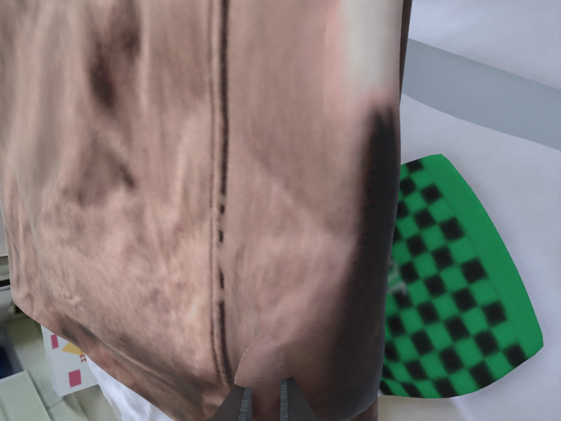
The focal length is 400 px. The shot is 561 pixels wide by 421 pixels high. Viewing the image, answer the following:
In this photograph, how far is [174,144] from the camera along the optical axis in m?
0.156

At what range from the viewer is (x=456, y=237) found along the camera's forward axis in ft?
0.519

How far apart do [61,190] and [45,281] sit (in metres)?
0.088

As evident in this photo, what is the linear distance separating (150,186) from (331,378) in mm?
105

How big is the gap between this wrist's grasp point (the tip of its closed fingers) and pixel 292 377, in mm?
12

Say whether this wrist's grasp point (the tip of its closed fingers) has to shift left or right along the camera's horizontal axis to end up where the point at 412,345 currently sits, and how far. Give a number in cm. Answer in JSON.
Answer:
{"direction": "right", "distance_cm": 6.1}

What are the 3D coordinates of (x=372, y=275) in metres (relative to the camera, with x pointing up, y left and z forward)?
(-0.018, -0.025, 0.110)

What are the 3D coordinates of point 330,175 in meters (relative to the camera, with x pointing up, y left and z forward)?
(0.009, -0.013, 0.102)

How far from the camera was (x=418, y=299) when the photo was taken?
0.171 m

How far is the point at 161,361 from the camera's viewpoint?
0.639 ft

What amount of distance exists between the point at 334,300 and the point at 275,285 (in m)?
0.019

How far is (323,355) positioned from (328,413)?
0.087 ft

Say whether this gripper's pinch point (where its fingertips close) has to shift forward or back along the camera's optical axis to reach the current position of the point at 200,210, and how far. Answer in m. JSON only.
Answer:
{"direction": "forward", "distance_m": 0.024}

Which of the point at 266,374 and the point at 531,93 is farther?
the point at 531,93

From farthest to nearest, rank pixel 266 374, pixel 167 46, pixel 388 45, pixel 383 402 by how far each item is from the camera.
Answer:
1. pixel 383 402
2. pixel 167 46
3. pixel 266 374
4. pixel 388 45

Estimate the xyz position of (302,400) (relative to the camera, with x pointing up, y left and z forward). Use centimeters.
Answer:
(-4.9, -0.6, 10.4)

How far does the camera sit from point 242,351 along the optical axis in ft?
0.497

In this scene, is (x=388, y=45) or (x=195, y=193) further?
(x=195, y=193)

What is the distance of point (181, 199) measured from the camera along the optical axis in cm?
15.8

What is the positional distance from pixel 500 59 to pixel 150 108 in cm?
13.7

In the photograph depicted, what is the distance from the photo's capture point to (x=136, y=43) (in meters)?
0.158

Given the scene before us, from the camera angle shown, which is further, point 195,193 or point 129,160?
point 129,160

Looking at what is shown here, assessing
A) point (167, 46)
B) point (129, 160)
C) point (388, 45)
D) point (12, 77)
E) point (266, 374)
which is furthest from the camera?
point (12, 77)

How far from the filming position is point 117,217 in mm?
184

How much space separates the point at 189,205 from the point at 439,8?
0.130 m

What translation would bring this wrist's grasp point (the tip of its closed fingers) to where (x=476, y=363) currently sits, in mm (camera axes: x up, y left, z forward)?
(-7, -80, 30)

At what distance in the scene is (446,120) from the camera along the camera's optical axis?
0.543 feet
